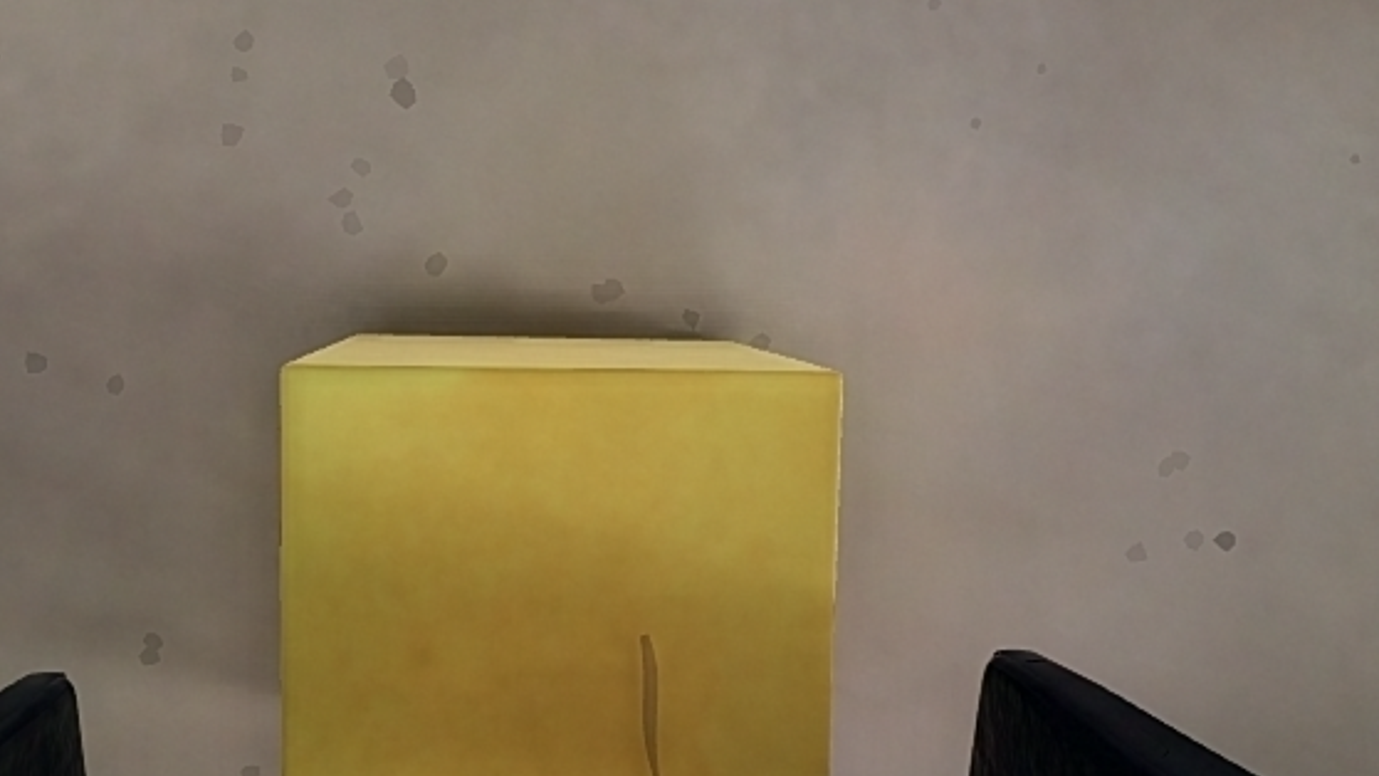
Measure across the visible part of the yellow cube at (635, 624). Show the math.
Real span ~ 6.0 cm
Endpoints: (281, 624), (834, 624)
Apparent span = 834 - 281 = 553 px
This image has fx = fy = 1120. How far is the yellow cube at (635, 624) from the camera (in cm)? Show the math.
Distance = focal length * real span / apparent span = 1120 * 6.0 / 553 = 12.2 cm
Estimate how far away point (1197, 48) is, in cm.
18.5
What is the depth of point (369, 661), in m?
0.120
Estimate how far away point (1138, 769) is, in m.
0.092
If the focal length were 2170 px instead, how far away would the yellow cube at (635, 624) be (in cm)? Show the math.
Distance = focal length * real span / apparent span = 2170 * 6.0 / 553 = 23.5 cm
